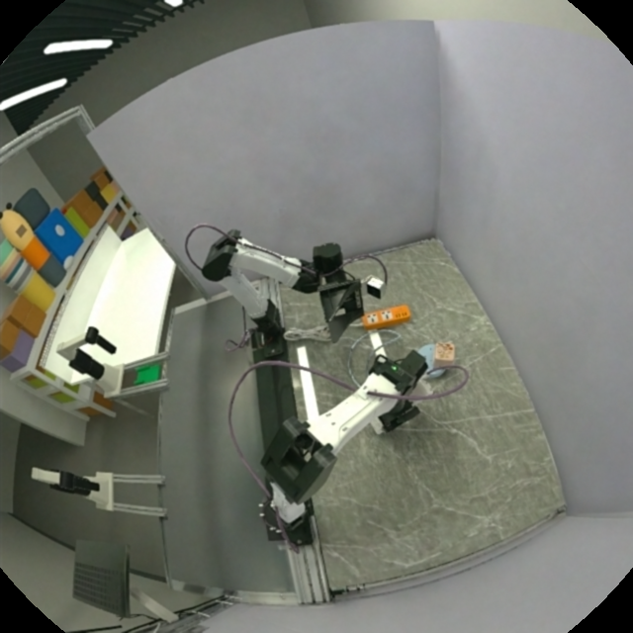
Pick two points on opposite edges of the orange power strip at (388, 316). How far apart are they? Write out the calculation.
True span ~ 17.4 cm
Edges: (360, 323), (410, 312)
Span in pixels = sqrt((410 - 360)**2 + (323 - 312)**2) = 51 px
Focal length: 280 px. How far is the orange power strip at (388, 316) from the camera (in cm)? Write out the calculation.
Depth = focal length * true span / span in pixels = 280 * 17.4 / 51 = 95.5 cm
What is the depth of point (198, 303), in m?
1.200
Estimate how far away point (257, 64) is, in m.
0.503
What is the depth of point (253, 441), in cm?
78.9
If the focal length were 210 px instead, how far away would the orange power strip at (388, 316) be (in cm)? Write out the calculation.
Depth = focal length * true span / span in pixels = 210 * 17.4 / 51 = 71.6 cm
